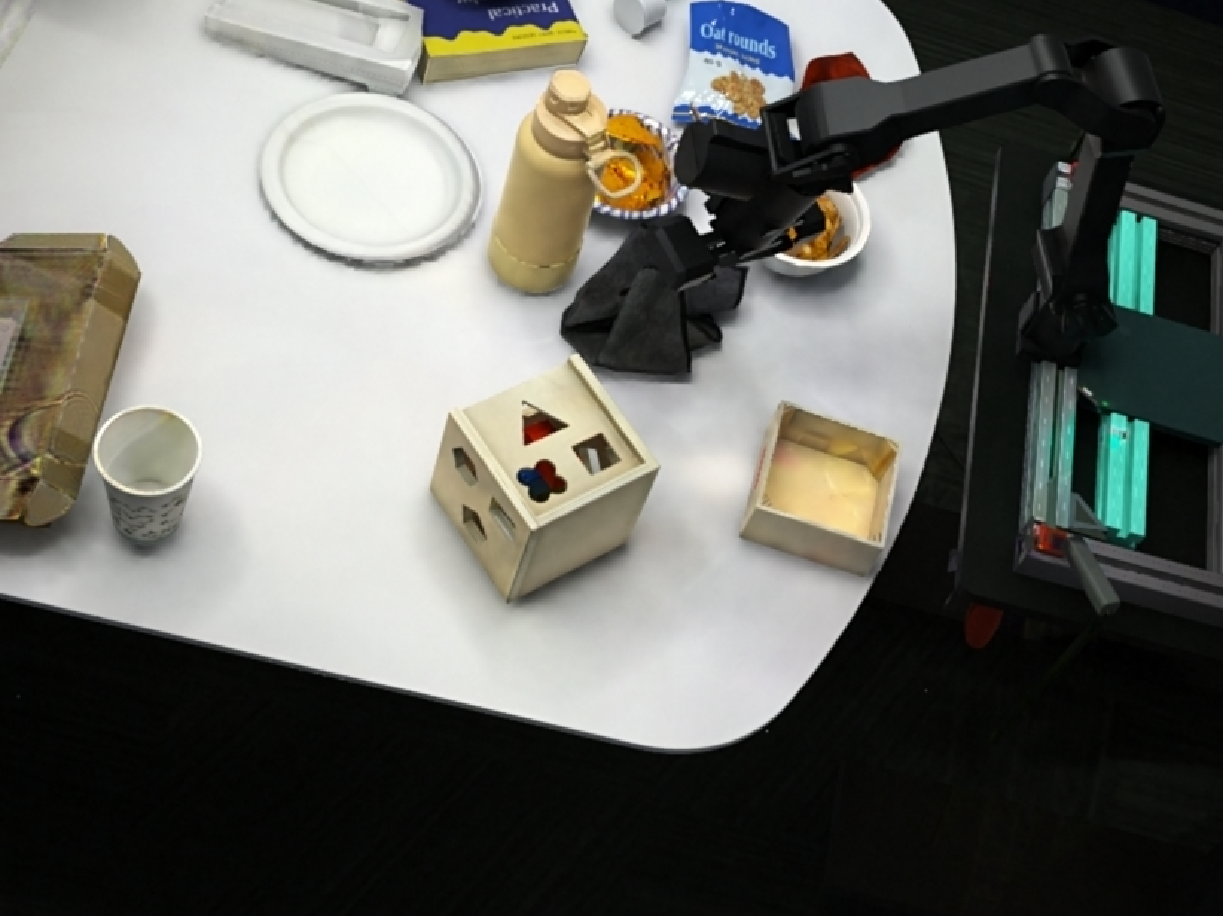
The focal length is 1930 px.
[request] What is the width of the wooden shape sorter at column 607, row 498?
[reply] 0.19 m
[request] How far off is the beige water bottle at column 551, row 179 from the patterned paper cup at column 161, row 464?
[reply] 0.44 m
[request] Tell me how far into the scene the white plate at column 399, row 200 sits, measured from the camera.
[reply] 2.01 m
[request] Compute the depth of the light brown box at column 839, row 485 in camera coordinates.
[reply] 1.95 m
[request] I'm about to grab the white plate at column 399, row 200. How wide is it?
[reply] 0.22 m
